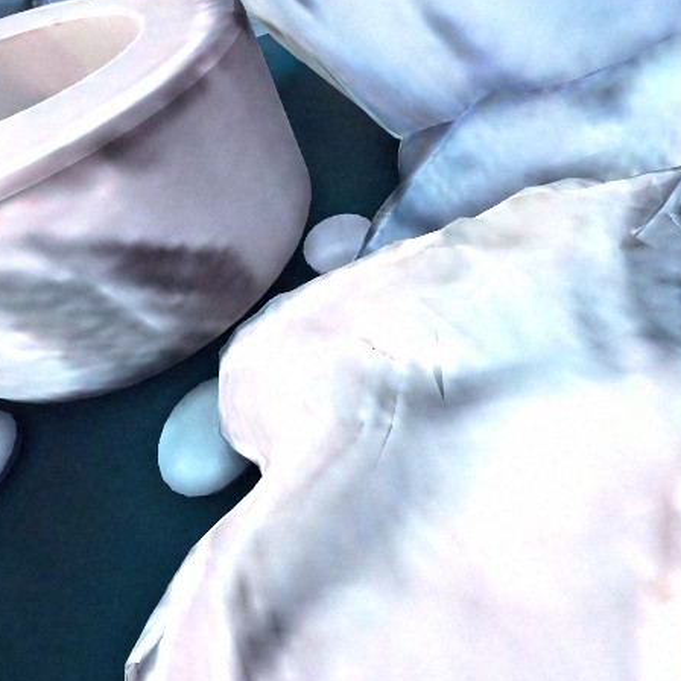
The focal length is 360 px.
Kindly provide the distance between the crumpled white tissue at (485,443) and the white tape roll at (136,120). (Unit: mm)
78
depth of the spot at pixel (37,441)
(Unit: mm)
111
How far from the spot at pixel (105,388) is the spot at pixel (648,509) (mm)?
115
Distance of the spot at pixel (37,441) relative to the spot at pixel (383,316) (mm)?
101
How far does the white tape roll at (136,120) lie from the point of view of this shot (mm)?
59
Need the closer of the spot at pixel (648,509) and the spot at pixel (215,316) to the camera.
spot at pixel (648,509)
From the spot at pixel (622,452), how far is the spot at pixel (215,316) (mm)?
91
